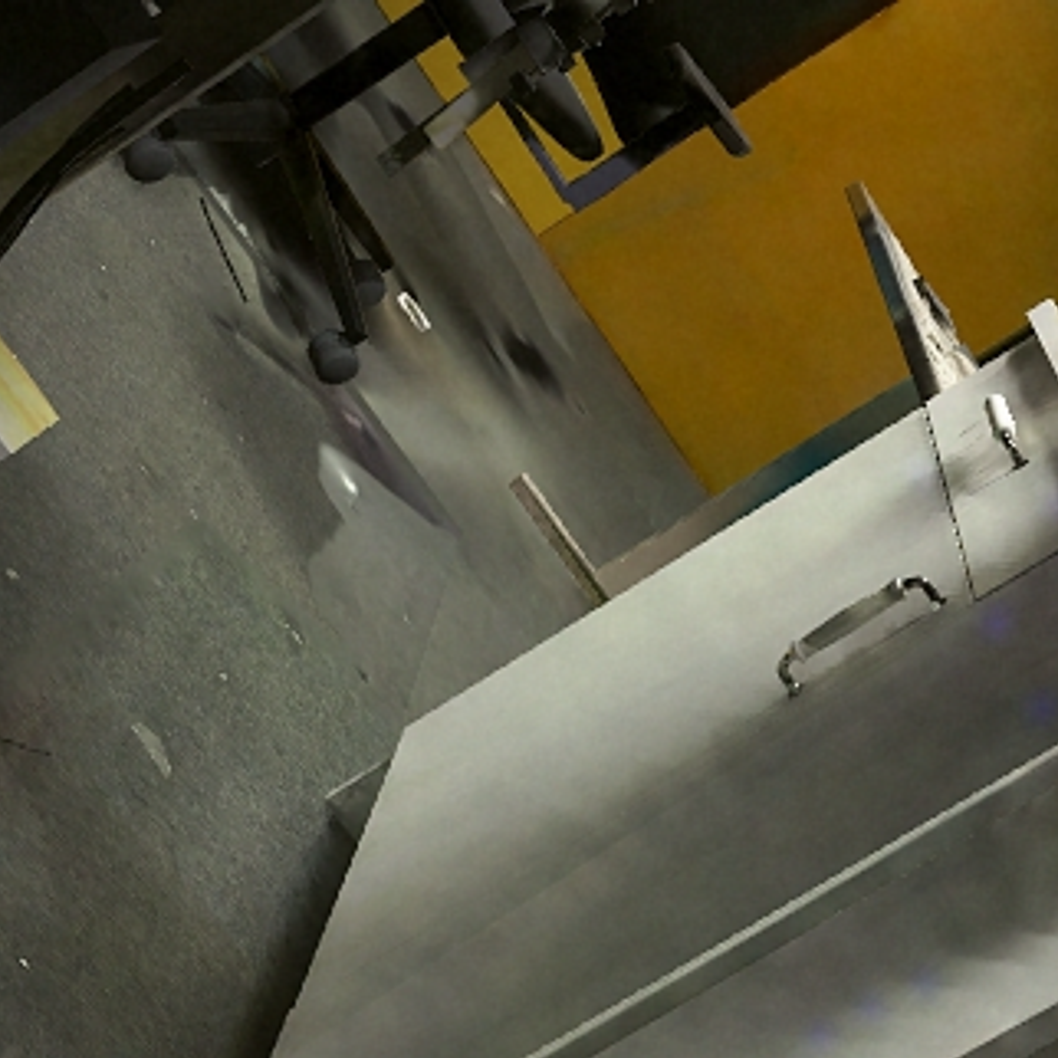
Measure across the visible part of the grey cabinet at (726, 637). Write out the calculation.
Real size: about 62.0 cm
Endpoints: (351, 863), (949, 504)
Size in the image = sqrt((949 - 351)^2 + (863 - 504)^2) = 697 px
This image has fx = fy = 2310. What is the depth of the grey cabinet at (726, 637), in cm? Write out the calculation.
Depth = focal length * real size / size in the image = 2310 * 62.0 / 697 = 205.5 cm
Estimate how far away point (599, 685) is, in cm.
208.3
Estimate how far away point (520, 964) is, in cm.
160.3
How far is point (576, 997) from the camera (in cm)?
149.6
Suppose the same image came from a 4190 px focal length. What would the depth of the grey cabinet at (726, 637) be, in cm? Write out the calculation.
Depth = focal length * real size / size in the image = 4190 * 62.0 / 697 = 372.7 cm
